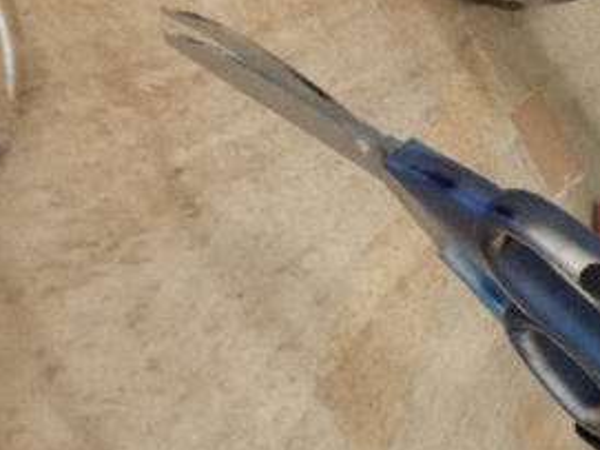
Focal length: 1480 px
Tell me how far into the scene the spot at x=145, y=165 sits, measured from the camera. -> around 531 mm
Of the blue-handled scissors near x=528, y=304 and the spot at x=319, y=169, which has the smaller depth? -> the blue-handled scissors near x=528, y=304
How far is the blue-handled scissors near x=528, y=304 away from the spot at x=366, y=211? -> around 273 mm
depth of the spot at x=191, y=329 -> around 512 mm
Looking at this photo, what's the depth of the spot at x=366, y=211? -> around 659 mm
So how far away from us is the spot at x=34, y=307 in this picture? -> around 451 mm
I need to know: is the spot at x=585, y=338 nearer the camera than the spot at x=202, y=94 is? (yes/no) -> yes
